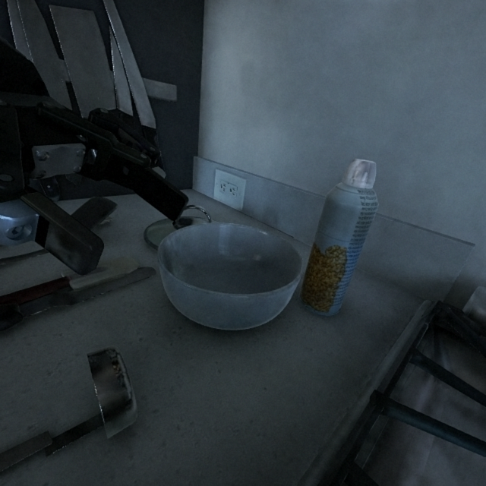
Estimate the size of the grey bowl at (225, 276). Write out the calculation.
True size ≈ 15.2 cm
Opposite edges: (160, 276), (301, 276)
Size in pixels = 301 - 160 = 141 px
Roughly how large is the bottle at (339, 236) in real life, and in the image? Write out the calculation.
True size ≈ 16.2 cm
Opposite edges: (315, 312), (356, 187)
Size in pixels = √((356 - 315)² + (312 - 187)²) = 132 px
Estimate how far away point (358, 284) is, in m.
0.402
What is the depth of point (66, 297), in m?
0.292
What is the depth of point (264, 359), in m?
0.252
